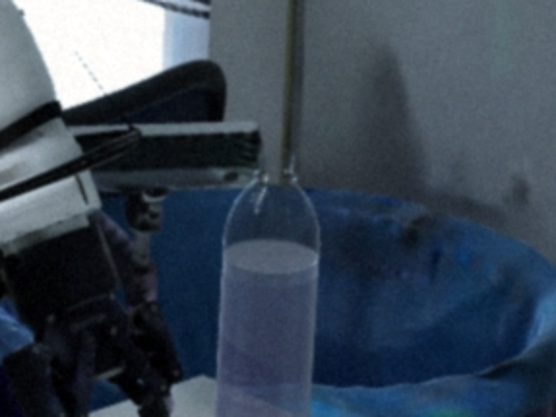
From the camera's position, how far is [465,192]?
15.099 ft

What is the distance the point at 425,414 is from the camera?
13.406 feet

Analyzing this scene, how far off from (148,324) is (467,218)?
122.3 centimetres

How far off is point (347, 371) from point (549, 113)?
0.300 meters

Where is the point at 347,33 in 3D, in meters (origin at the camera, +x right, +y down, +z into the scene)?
(0.066, -0.165, 4.666)

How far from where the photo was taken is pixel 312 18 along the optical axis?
184.81 inches

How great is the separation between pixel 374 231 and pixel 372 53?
0.724 ft

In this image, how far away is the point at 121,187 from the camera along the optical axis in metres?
3.832

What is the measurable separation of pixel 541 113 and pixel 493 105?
0.059m

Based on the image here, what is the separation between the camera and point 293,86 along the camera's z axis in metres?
4.722

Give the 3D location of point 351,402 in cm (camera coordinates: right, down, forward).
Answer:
(6.1, 16.0, 407.2)

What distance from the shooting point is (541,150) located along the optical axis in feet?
14.841

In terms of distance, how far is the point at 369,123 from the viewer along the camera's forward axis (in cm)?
467.2

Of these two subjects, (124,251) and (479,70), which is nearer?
(124,251)

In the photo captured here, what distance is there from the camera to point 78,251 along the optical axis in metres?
3.358
